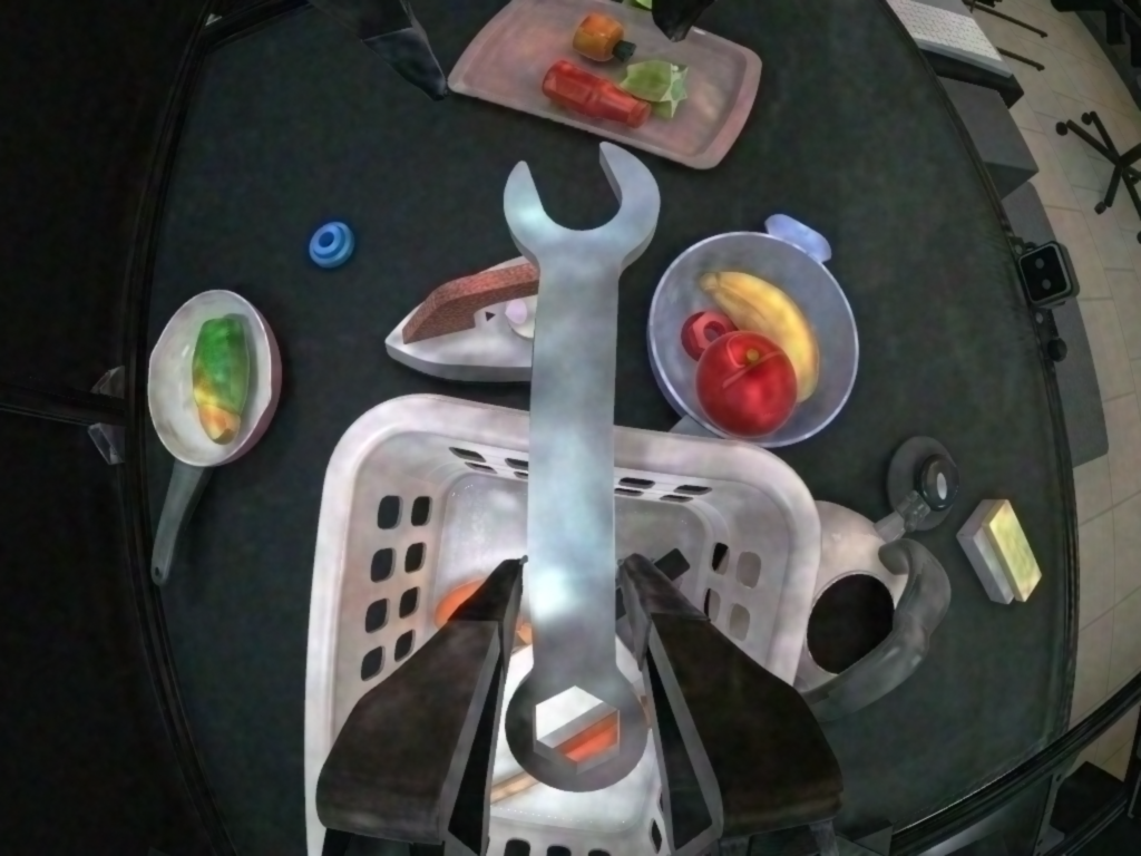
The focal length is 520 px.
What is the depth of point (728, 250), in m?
0.28
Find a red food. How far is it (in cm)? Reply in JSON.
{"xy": [754, 380], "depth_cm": 24.1}
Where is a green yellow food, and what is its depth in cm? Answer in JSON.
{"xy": [224, 406], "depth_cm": 28.0}
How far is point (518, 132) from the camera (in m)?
0.33
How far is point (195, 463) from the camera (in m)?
0.28
